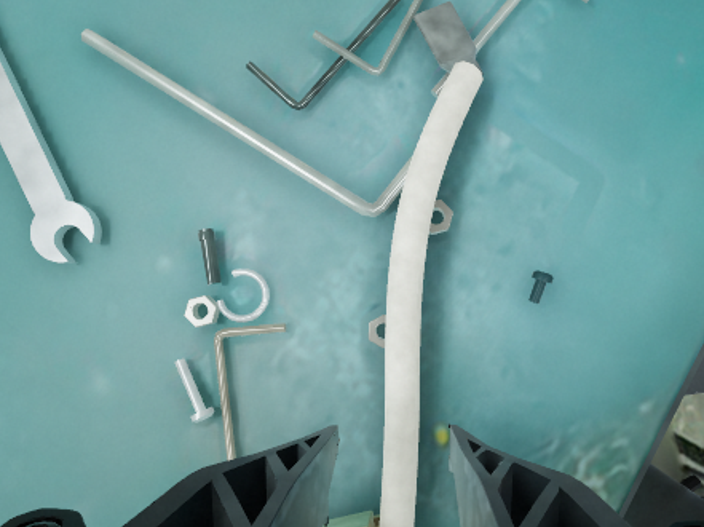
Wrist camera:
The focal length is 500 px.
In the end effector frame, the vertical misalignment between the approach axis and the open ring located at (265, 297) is 3.4 centimeters up.
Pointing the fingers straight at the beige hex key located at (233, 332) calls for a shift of 4.5 centimeters to the left and 2.4 centimeters up.
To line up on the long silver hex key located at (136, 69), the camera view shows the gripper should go up.
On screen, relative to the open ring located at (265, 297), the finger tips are lower.
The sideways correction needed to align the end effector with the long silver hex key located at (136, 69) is 7.3 centimeters to the left.
